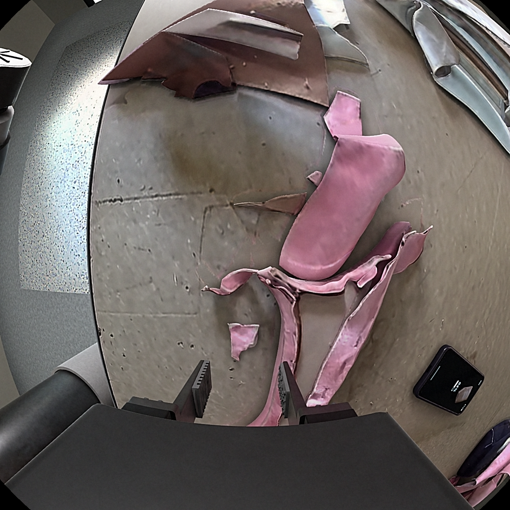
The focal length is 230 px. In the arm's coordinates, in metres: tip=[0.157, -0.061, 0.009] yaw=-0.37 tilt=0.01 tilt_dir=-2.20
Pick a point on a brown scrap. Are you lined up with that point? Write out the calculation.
Brown scrap: pixel (277, 204)
Where the gripper would land: (246, 340)
Error right in the image ≈ 0.029 m
Error up in the image ≈ 0.135 m
Image right, in the arm's axes = (cos(yaw), sin(yaw)) = (cos(-0.37), sin(-0.37)) = (0.932, -0.362)
Image up, in the arm's axes = (-sin(yaw), cos(yaw)) = (0.362, 0.932)
Move = error right × image right + error up × image up = 0.029 × (0.932, -0.362) + 0.135 × (0.362, 0.932) = (0.076, 0.115) m
Target = tip + move = (0.157, -0.061) + (0.076, 0.115) = (0.233, 0.054) m
Length of the move = √(0.076² + 0.115²) = 0.138 m
Lined up (within 0.02 m)? 0.138 ≥ 0.02, so no
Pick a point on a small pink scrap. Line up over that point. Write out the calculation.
Small pink scrap: pixel (244, 332)
Where the gripper would land: (246, 340)
Error right in the image ≈ -0.002 m
Error up in the image ≈ 0.009 m
Image right, in the arm's axes = (cos(yaw), sin(yaw)) = (cos(-0.37), sin(-0.37)) = (0.932, -0.362)
Image up, in the arm's axes = (-sin(yaw), cos(yaw)) = (0.362, 0.932)
Move = error right × image right + error up × image up = -0.002 × (0.932, -0.362) + 0.009 × (0.362, 0.932) = (0.001, 0.009) m
Target = tip + move = (0.157, -0.061) + (0.001, 0.009) = (0.158, -0.052) m
Length of the move = √(0.001² + 0.009²) = 0.009 m
Lined up already (within 0.02 m)? 0.009 < 0.02, so yes
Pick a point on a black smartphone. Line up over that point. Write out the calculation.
Black smartphone: pixel (454, 369)
Where the gripper would land: (246, 340)
Error right in the image ≈ 0.290 m
Error up in the image ≈ -0.074 m
Image right, in the arm's axes = (cos(yaw), sin(yaw)) = (cos(-0.37), sin(-0.37)) = (0.932, -0.362)
Image up, in the arm's axes = (-sin(yaw), cos(yaw)) = (0.362, 0.932)
Move = error right × image right + error up × image up = 0.290 × (0.932, -0.362) + (-0.074) × (0.362, 0.932) = (0.243, -0.174) m
Target = tip + move = (0.157, -0.061) + (0.243, -0.174) = (0.400, -0.235) m
Length of the move = √(0.243² + (-0.174)²) = 0.299 m
Lined up already (within 0.02 m)? 0.299 ≥ 0.02, so no
